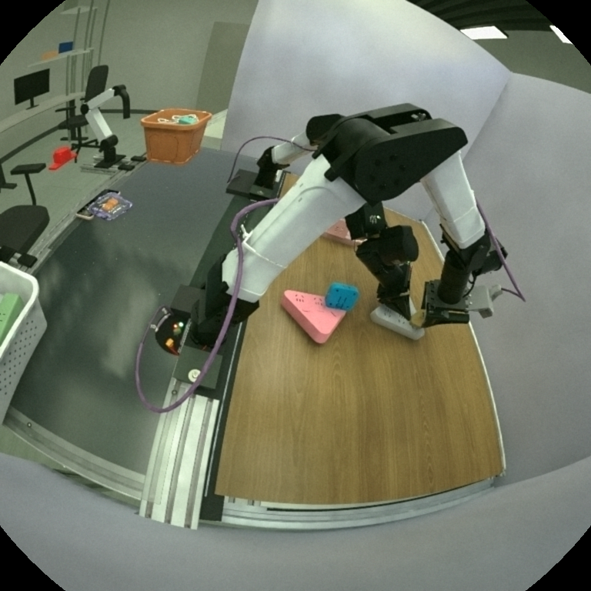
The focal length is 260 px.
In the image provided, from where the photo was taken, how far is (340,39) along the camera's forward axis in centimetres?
62.0

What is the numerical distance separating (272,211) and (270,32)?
3.181ft

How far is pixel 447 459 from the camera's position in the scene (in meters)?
0.417

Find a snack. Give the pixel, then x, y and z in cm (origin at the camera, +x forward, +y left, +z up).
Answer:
(111, 208), at (54.9, 50.1, 23.7)

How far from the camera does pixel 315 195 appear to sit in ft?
0.775

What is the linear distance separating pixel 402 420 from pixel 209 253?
22.44 inches

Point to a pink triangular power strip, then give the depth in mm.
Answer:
(321, 322), 502 mm

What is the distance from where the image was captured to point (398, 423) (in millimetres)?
451

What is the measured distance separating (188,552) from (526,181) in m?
1.161

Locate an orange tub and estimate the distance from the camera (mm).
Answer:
(182, 139), 744 mm

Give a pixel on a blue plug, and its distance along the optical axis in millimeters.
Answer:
(345,298), 536 millimeters

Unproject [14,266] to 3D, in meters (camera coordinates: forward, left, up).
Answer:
(0.386, 0.745, 0.076)

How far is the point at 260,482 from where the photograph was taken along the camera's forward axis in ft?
1.057

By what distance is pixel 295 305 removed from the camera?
1.714 feet

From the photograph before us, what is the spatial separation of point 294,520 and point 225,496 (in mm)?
132

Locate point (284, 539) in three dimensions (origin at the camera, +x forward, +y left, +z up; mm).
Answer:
(263, 17, -363)

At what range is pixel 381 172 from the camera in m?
0.203

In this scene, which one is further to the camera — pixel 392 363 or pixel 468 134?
pixel 468 134

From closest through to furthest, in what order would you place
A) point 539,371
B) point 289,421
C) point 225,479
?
point 225,479
point 289,421
point 539,371

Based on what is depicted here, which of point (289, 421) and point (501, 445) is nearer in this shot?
point (289, 421)

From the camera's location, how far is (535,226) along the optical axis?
52.6cm
